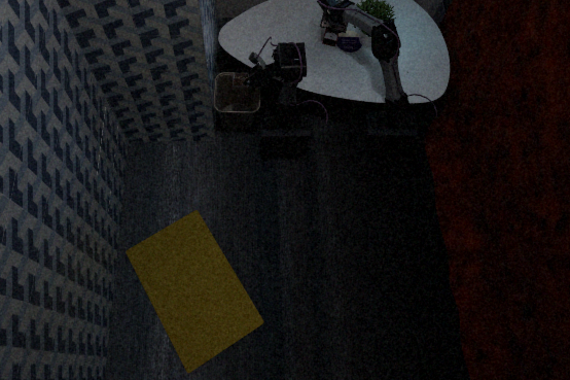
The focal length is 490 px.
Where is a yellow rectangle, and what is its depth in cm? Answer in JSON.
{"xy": [185, 310], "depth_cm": 205.6}
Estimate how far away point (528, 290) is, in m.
1.72
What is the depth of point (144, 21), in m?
1.57
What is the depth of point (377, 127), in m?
2.10
